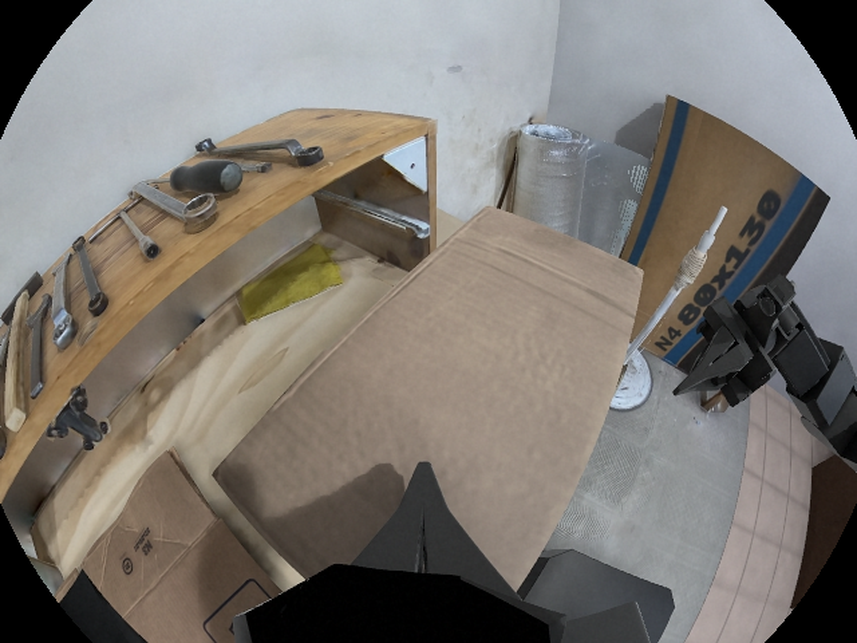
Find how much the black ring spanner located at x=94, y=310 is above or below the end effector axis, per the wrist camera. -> Up: 2.2 in
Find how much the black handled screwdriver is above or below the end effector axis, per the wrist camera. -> Up: 5.1 in
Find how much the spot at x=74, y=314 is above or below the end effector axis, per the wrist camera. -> Up: 2.0 in
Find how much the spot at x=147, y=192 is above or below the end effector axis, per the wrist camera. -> Up: 5.5 in
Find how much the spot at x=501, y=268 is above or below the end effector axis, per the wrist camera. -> Up: 1.8 in
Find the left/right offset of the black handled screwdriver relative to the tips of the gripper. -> Left: 6.7 in
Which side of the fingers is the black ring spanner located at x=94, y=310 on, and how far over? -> Left: 9.5 in
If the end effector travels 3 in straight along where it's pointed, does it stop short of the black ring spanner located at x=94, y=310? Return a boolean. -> False
